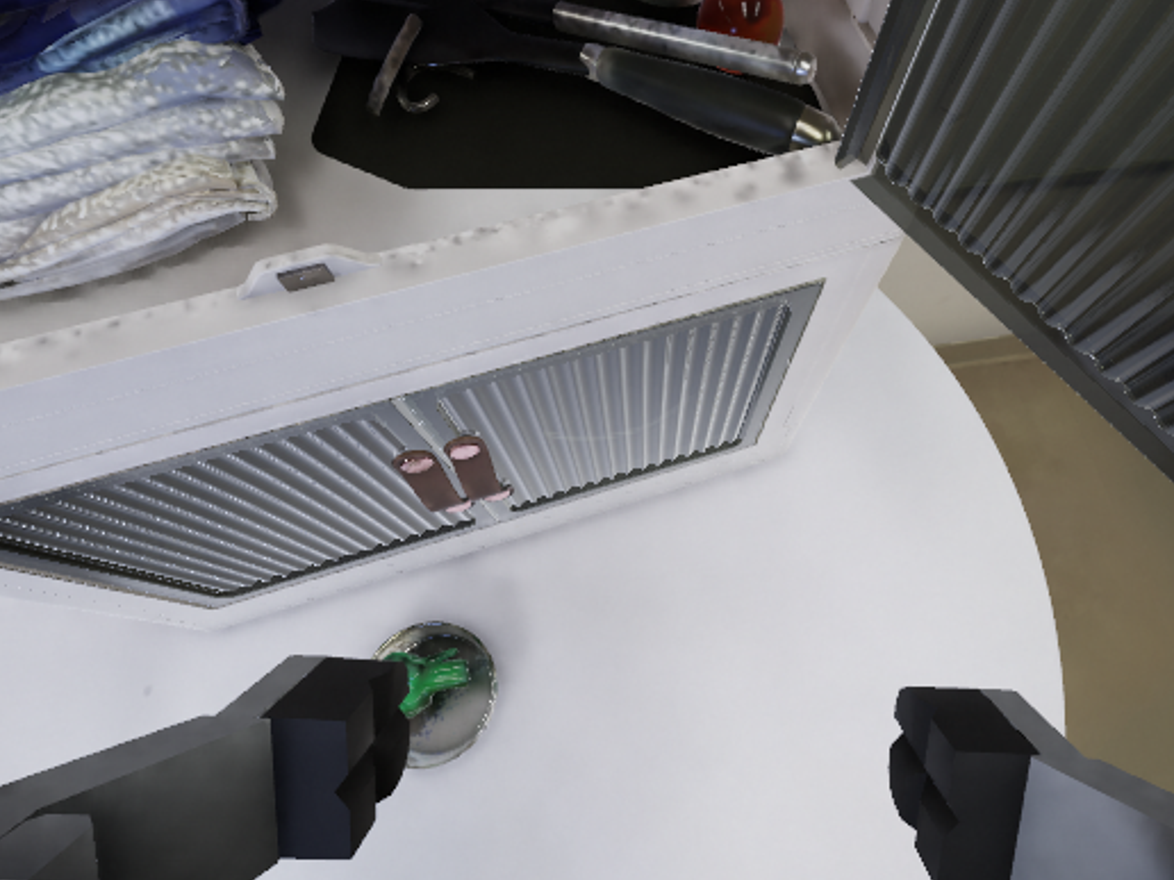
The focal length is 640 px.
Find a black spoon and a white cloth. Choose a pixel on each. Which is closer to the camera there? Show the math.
Black spoon: at (467, 35), depth ≈ 27.5 cm
White cloth: at (112, 162), depth ≈ 21.1 cm
Comparison: 21.1 < 27.5
Closer: white cloth
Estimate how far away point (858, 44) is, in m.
0.26
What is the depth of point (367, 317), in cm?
21.8
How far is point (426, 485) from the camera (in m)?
0.34
